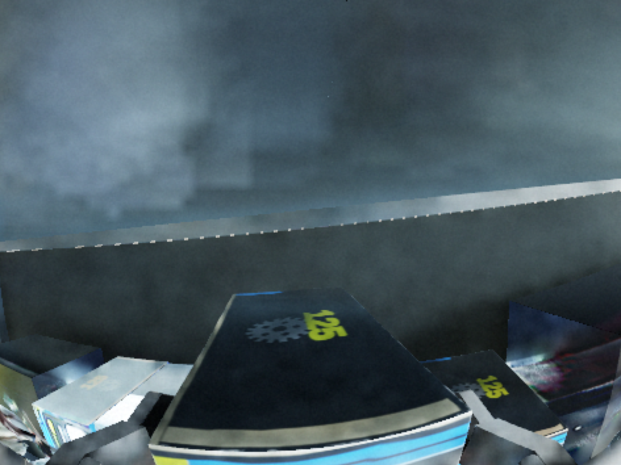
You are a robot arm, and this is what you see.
Distance of the box near (87, 406) from the lens? (in centimetres) No need to be exact. Just the number.
=> 17
So which is further, the surface at (530, 372) or the surface at (550, 273)?
=> surface at (550, 273)
Given the surface at (49, 348) and the surface at (487, 372), return the one farther from the camera.
=> surface at (49, 348)
Does the gap between the lens and the surface at (399, 254) exceed 70 centimetres?
=> No.
Tell me how far into the scene the surface at (249, 238) sits, measured from the camera. (in centimetres) No need to be exact. Just the number.
=> 36
how far the surface at (550, 273) from the surface at (465, 302)
(in centimetres) No need to be exact. Just the number.
=> 16
